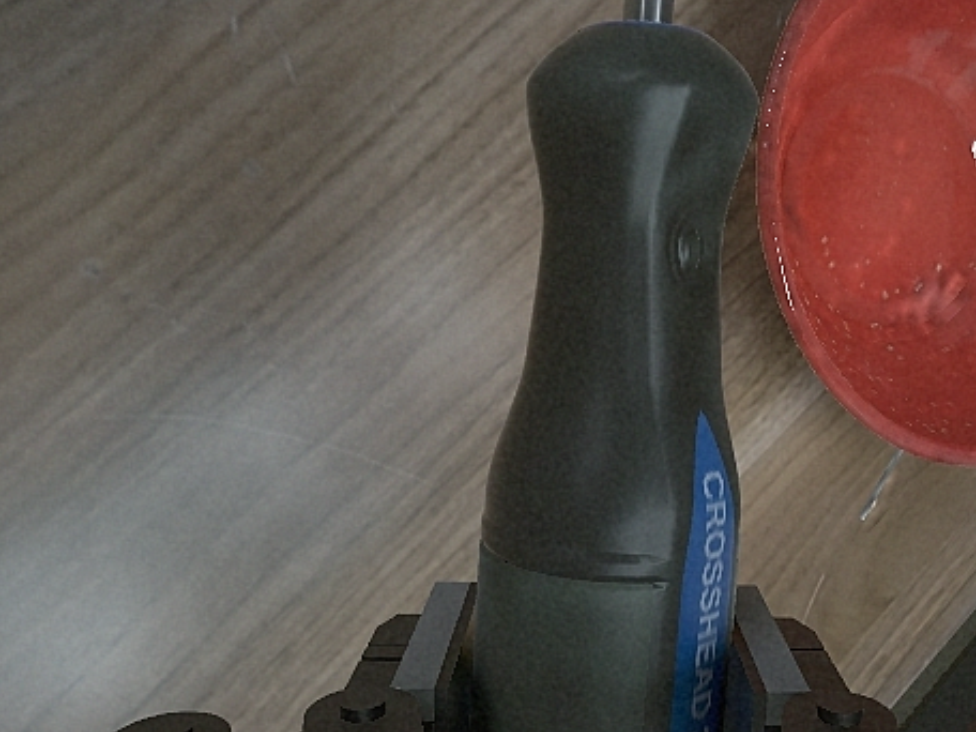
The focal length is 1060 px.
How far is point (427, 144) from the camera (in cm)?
28.5
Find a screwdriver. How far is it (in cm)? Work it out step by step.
Location: (555, 703)
Edge pixels: (509, 410), (727, 423)
Size in the image = sqrt((727 - 509)^2 + (423 - 410)^2) = 218 px
Actual size: about 2.6 cm
Distance = focal length * actual size / size in the image = 1060 * 2.6 / 218 = 12.6 cm
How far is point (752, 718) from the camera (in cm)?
12.0
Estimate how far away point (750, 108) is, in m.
0.122
